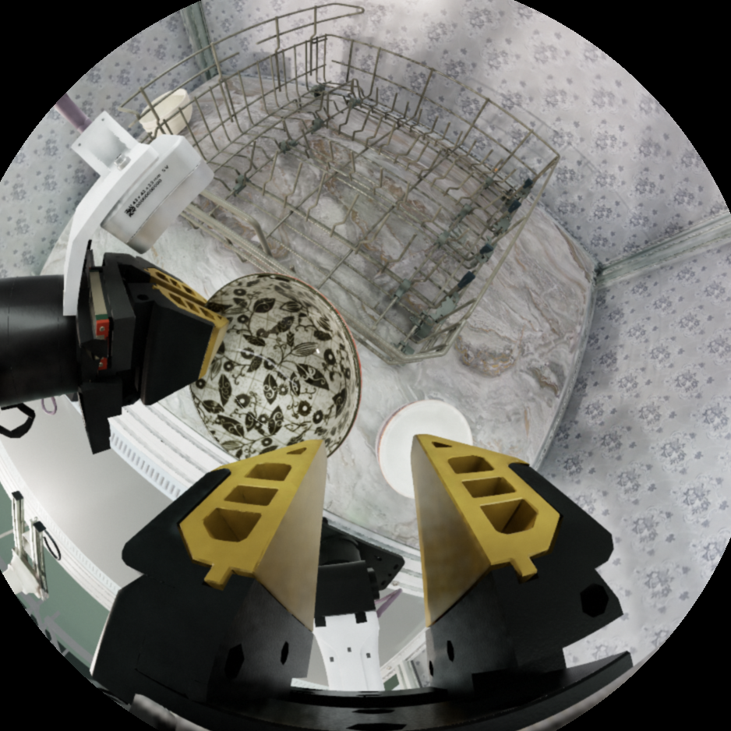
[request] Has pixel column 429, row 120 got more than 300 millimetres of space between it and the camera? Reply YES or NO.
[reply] YES.
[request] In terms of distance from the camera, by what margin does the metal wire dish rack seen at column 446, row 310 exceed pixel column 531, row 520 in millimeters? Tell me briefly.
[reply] My estimate is 279 millimetres.
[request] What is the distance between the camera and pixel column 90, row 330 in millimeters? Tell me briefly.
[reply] Close to 62 millimetres.
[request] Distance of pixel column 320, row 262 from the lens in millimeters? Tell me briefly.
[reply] That's 387 millimetres.
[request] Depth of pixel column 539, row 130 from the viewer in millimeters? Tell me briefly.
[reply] It's roughly 321 millimetres from the lens.
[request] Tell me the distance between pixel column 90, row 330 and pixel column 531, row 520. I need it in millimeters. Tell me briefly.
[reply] Straight line: 135 millimetres.
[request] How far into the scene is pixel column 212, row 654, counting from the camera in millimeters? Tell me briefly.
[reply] About 15 millimetres.
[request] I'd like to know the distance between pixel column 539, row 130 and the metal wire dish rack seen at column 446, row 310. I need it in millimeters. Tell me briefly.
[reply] I'd say 442 millimetres.
